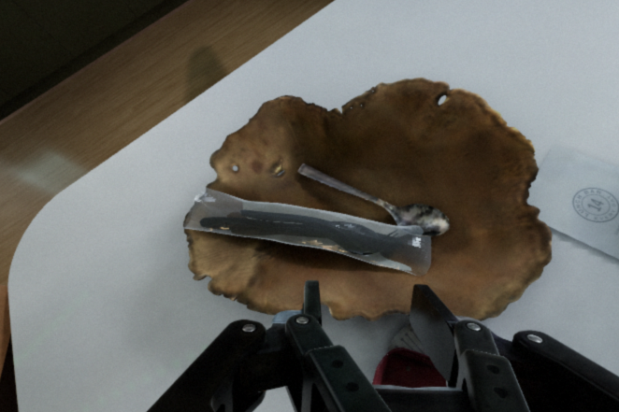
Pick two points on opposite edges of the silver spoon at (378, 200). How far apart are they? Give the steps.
True span ≈ 16.2 cm
Edges: (301, 166), (447, 230)
Apparent span = sqrt((447 - 301)^2 + (230 - 166)^2) = 159 px
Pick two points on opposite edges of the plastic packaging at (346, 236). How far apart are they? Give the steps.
True span ≈ 22.1 cm
Edges: (191, 205), (430, 253)
Apparent span = sqrt((430 - 191)^2 + (253 - 205)^2) = 244 px
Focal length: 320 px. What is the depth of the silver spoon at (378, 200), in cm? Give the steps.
Depth = focal length * true span / apparent span = 320 * 16.2 / 159 = 32.6 cm
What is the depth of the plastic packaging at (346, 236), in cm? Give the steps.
Depth = focal length * true span / apparent span = 320 * 22.1 / 244 = 29.0 cm
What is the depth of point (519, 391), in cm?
8.1
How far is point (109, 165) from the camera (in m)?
0.464
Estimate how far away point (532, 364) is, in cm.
10.8
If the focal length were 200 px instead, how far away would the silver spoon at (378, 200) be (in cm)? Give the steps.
Depth = focal length * true span / apparent span = 200 * 16.2 / 159 = 20.4 cm
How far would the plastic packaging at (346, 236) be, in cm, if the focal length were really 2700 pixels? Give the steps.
Depth = focal length * true span / apparent span = 2700 * 22.1 / 244 = 244.5 cm
